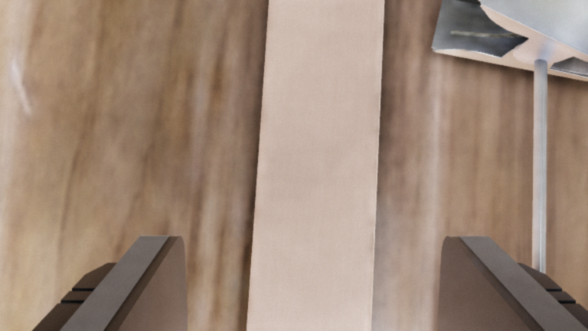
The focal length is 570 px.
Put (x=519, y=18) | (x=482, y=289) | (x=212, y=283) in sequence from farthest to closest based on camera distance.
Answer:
(x=212, y=283) > (x=519, y=18) > (x=482, y=289)

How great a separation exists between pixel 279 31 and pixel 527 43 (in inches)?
2.18

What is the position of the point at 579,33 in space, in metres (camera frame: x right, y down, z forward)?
(0.061, -0.028, 0.122)

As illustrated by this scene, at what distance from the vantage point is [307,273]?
125mm

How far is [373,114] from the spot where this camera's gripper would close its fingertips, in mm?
47

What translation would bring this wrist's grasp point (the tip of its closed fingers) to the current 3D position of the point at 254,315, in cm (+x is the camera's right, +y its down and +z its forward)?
(-1.2, 1.0, 2.8)

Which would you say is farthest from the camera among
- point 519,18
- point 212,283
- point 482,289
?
point 212,283

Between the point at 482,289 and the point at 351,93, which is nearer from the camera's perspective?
the point at 482,289

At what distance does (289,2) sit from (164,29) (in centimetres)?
3.5

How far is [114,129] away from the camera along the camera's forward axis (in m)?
0.144

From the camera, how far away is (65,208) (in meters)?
0.142

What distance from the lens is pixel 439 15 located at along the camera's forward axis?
143mm

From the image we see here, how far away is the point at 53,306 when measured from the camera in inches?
5.46

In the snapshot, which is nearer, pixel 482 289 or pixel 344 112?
pixel 482 289

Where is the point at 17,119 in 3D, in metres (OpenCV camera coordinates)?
(-0.070, -0.012, 0.144)

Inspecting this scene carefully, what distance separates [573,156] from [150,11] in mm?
113

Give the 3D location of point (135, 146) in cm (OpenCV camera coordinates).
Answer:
(-4.0, -0.5, 14.3)

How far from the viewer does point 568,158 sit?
0.142m

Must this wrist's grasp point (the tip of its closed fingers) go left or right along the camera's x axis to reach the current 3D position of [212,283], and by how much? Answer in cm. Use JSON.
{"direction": "left", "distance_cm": 2.3}

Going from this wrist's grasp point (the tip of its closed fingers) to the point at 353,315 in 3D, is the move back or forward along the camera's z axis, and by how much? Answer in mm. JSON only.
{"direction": "forward", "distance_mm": 24}

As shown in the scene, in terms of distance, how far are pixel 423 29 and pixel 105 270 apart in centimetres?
9.9

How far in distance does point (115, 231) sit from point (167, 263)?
5.7cm

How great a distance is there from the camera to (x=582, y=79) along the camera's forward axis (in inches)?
5.31

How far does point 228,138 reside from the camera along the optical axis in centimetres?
14.4

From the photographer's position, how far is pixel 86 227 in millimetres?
141
